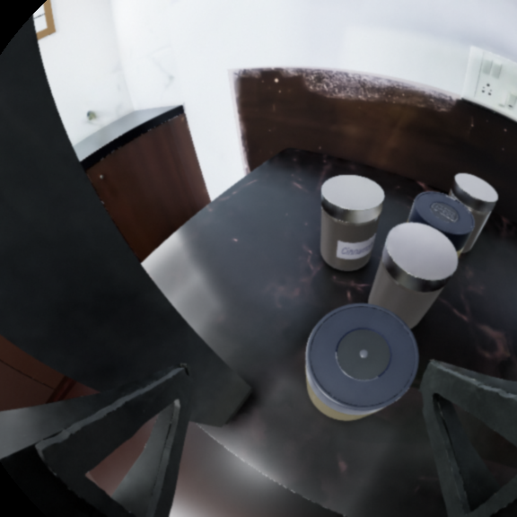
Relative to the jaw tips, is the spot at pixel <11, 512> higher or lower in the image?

Lower.

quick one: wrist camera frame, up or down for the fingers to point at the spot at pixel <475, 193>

Up.

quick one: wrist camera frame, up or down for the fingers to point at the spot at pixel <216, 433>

Down.

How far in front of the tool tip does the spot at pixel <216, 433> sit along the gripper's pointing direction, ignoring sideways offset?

3.5 inches.

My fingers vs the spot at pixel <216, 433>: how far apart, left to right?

Left by 3.6 inches.

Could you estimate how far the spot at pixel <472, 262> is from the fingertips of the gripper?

15.7 inches.

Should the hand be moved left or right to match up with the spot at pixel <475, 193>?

Right.

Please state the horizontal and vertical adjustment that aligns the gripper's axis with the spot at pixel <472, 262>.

Right by 11.6 inches, down by 1.3 inches.

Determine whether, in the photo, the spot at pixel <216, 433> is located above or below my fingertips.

Below.

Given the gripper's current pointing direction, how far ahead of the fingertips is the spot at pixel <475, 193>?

9.2 inches.

